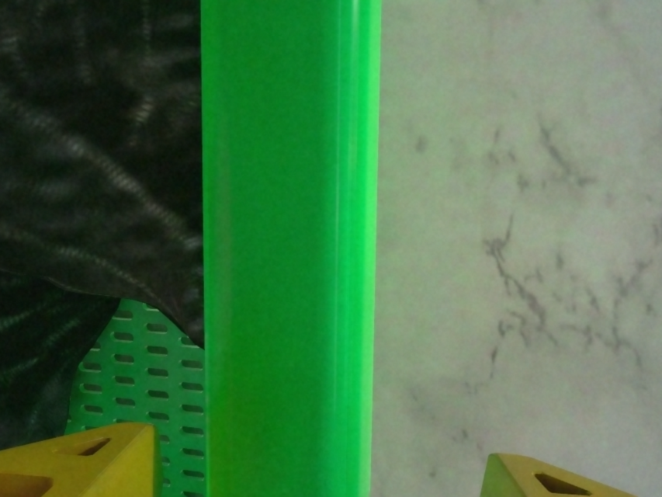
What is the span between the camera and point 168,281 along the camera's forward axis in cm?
14.3

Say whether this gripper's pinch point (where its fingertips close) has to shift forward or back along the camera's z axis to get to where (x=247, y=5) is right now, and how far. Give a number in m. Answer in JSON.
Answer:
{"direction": "back", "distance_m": 0.017}

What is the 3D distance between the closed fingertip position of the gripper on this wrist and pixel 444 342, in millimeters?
94

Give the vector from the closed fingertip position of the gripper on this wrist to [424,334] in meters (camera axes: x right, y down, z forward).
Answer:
(0.029, -0.008, 0.088)

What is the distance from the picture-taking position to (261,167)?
80mm

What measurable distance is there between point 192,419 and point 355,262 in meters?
0.134

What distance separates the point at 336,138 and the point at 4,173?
0.261ft

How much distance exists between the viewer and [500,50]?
16.9cm

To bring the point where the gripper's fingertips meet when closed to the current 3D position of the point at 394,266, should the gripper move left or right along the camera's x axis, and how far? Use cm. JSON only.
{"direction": "right", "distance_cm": 2.0}

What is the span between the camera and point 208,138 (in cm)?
8.3

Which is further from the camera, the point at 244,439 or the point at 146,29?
the point at 146,29

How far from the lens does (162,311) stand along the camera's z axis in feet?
0.497

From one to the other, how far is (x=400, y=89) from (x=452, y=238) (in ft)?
0.148

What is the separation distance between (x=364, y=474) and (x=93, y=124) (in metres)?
0.093

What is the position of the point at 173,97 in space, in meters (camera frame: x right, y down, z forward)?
(-0.034, -0.033, 0.130)

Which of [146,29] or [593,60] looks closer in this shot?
[146,29]

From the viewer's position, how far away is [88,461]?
0.248 feet

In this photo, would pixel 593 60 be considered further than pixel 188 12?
Yes

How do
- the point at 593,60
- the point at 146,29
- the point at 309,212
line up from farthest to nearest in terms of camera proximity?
the point at 593,60 → the point at 146,29 → the point at 309,212

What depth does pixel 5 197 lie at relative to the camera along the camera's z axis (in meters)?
0.122

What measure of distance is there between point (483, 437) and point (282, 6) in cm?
14.6

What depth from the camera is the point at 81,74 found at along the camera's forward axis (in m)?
0.127

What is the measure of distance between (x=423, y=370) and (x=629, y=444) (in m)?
0.060

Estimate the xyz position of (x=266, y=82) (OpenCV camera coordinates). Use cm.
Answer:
(-0.8, -2.2, 7.9)

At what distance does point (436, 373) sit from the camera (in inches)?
7.22

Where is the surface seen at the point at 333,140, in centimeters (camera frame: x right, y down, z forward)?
(0.0, -1.4, 7.9)

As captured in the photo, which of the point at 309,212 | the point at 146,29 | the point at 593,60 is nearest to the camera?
the point at 309,212
